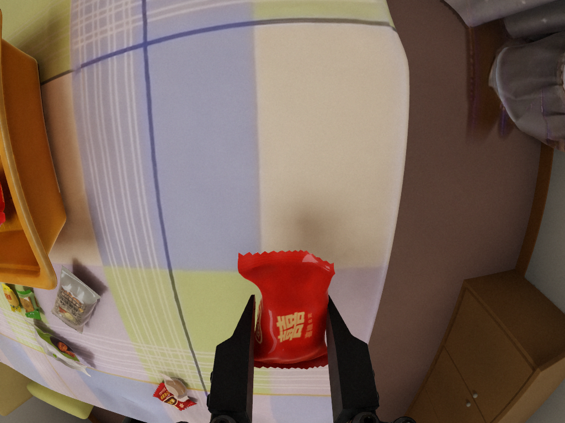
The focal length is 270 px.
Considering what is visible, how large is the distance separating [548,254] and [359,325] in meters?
1.353

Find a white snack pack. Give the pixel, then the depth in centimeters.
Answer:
(69,357), 21.7 centimeters

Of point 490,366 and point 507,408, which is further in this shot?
point 490,366

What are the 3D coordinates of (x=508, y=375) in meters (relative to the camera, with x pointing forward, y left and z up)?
(0.629, -0.854, -0.619)

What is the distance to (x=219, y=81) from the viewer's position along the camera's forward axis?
0.149 m

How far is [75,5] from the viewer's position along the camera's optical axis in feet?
0.386

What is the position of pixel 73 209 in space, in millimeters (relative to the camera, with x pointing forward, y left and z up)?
(179, 175, 2)

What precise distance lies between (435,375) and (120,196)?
67.62 inches

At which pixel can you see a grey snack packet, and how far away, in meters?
[69, 305], 0.188 meters

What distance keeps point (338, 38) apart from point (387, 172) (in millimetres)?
89

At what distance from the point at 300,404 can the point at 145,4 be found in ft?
1.294

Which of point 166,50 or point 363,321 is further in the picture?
point 363,321

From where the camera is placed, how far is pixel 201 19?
132 mm

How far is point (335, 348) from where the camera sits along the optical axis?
0.298ft

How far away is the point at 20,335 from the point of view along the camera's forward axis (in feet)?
0.817

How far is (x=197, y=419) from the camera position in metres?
0.275

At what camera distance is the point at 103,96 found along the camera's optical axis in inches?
5.85

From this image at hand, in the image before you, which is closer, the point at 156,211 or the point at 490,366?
the point at 156,211

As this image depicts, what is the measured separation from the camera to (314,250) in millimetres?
184

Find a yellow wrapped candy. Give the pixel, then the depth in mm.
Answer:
[13,302], 212 mm

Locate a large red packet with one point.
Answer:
(284, 307)

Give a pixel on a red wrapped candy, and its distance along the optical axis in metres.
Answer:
(166, 397), 0.238 metres
